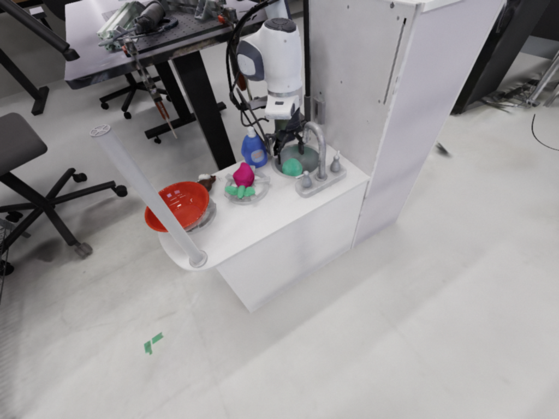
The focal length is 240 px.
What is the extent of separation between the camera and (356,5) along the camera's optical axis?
1.531ft

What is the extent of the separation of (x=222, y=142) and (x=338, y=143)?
1.486 ft

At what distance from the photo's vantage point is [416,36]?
1.374ft

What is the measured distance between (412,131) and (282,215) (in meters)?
0.409

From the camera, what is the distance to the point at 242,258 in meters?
0.617

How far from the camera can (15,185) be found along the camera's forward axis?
1.078 m

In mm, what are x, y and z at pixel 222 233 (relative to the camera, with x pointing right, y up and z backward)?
(-146, -63, -613)

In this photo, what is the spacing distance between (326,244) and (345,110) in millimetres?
441

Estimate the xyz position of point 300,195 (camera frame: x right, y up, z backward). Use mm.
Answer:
(58, 40, -657)

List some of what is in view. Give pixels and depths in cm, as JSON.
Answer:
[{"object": "beetroot plushy", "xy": [243, 178], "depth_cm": 65.3}, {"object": "blue detergent bottle", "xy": [256, 147], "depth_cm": 69.4}, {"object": "toy tap spout", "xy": [321, 172], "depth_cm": 64.6}]

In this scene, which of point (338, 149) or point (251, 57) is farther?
point (338, 149)

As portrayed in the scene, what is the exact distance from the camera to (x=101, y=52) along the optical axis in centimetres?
64.8

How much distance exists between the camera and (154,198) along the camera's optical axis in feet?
1.259

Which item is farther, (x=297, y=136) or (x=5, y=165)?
(x=5, y=165)

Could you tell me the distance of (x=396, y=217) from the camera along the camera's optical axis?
3.379 ft

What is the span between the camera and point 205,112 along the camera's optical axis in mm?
819

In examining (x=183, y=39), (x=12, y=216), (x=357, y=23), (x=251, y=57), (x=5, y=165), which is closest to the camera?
(x=357, y=23)

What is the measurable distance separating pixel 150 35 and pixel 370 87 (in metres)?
0.589
